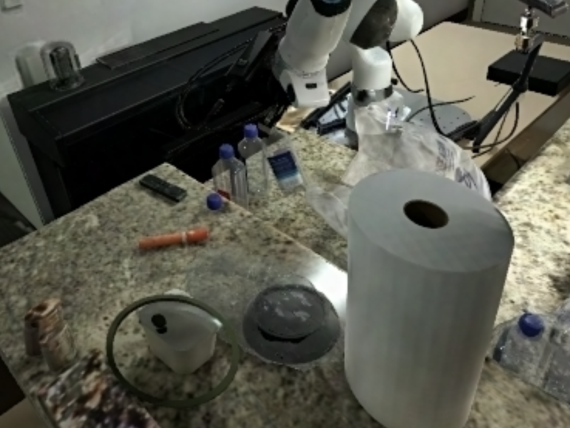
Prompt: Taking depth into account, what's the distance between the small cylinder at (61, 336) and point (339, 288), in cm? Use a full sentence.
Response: The direct distance between the small cylinder at (61, 336) and point (339, 288) works out to 42.7 cm.

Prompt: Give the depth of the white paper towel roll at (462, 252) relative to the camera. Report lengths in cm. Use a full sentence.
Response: The white paper towel roll at (462, 252) has a depth from the camera of 50.1 cm.

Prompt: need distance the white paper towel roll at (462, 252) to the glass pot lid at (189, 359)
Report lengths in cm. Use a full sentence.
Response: The vector from the white paper towel roll at (462, 252) to the glass pot lid at (189, 359) has a length of 36.5 cm.

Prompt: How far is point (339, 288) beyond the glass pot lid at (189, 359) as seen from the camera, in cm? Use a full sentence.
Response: The offset in depth of point (339, 288) relative to the glass pot lid at (189, 359) is 19.0 cm.

